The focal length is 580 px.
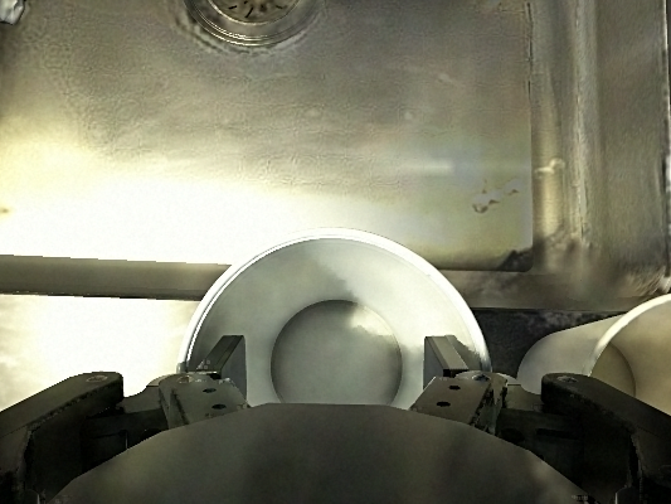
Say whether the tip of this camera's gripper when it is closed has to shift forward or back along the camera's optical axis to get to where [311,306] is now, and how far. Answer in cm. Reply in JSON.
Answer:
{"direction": "forward", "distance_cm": 8.0}

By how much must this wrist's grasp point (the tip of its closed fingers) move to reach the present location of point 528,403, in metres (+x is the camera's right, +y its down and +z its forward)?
(0.044, -0.001, -0.055)

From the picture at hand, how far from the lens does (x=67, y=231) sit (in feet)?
1.49

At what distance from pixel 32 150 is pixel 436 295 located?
1.328ft

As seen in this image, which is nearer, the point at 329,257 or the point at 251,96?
the point at 329,257

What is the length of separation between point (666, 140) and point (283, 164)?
0.868 ft

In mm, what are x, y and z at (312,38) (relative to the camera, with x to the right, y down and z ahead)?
(-18, -174, 477)

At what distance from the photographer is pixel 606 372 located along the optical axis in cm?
28.9

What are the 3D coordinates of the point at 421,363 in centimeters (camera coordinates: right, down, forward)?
(3.4, 4.4, 22.8)

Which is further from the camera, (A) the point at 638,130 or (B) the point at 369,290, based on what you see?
(A) the point at 638,130

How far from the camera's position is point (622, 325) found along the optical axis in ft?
0.63

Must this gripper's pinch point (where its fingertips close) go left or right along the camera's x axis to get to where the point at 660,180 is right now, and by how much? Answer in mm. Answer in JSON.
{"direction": "right", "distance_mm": 186}

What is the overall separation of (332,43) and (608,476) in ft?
1.40

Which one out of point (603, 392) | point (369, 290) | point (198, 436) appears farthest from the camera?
point (369, 290)

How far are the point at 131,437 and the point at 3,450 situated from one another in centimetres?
3.6

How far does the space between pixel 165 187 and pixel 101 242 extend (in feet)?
0.21

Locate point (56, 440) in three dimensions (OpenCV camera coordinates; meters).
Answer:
(-0.053, 0.036, 0.111)

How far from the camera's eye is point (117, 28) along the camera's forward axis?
477 millimetres

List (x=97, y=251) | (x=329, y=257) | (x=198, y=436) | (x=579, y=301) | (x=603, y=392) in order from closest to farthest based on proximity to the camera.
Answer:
(x=198, y=436)
(x=603, y=392)
(x=329, y=257)
(x=579, y=301)
(x=97, y=251)

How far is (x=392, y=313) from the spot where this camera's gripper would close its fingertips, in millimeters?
61

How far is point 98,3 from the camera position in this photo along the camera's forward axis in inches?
18.88

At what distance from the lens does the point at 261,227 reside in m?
0.46

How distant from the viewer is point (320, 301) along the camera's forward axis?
26.5 cm

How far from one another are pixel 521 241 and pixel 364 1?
0.23m

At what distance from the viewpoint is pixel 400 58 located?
47.3 centimetres

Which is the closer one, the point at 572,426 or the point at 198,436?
the point at 198,436

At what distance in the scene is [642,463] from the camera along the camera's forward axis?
0.09m
